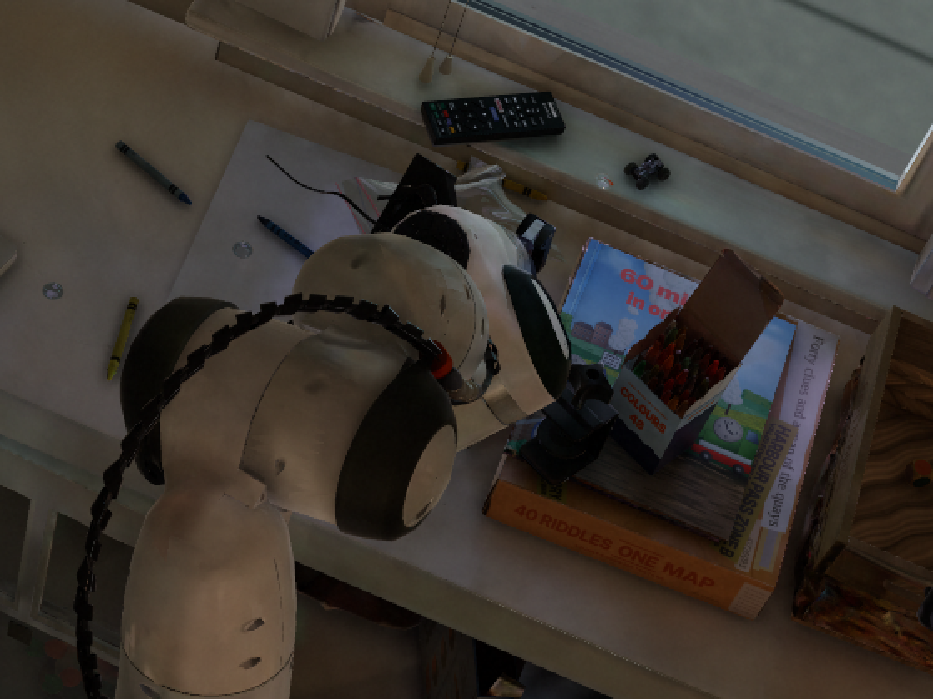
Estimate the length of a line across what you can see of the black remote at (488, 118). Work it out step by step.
Real size ≈ 13.1 cm
Endpoints: (423, 124), (560, 113)
Size in the image = √((560 − 423)² + (124 − 113)²) = 137 px
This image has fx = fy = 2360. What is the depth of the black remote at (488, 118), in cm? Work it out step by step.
Distance from the camera = focal length × real size ÷ size in the image = 2360 × 13.1 ÷ 137 = 225.7 cm
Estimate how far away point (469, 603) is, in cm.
196.7
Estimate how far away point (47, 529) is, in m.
2.127
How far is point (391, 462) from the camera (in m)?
1.413
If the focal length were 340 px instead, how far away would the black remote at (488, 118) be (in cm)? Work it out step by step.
Distance from the camera = focal length × real size ÷ size in the image = 340 × 13.1 ÷ 137 = 32.5 cm
